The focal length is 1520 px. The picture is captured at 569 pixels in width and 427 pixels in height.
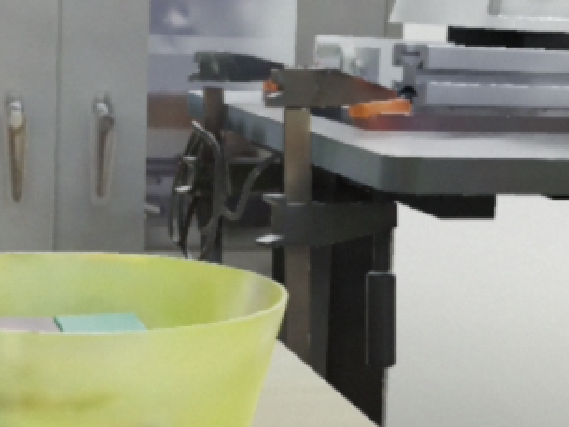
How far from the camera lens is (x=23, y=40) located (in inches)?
73.72

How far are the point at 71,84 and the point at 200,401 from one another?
1.537m

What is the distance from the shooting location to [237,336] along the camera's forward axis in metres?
0.395

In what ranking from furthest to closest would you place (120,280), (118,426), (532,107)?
(532,107)
(120,280)
(118,426)

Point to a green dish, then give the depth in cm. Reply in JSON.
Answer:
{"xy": [183, 420], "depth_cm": 39.2}

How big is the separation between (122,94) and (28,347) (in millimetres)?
1564

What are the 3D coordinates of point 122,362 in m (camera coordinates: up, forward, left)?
(-0.037, 0.376, 0.040)

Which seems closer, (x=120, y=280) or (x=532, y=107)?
(x=120, y=280)

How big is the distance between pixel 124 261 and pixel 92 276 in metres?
0.011

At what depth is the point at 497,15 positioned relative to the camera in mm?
1190

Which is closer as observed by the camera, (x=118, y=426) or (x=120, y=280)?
(x=118, y=426)

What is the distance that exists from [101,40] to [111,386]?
1.557 metres

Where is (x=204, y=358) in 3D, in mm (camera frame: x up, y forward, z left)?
(-37, 388, 20)

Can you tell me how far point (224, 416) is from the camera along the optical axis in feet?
1.327

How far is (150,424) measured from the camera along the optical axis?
38.6 centimetres

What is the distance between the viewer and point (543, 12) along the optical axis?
1212 millimetres

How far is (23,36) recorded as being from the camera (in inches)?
73.70

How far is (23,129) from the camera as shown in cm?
185.5
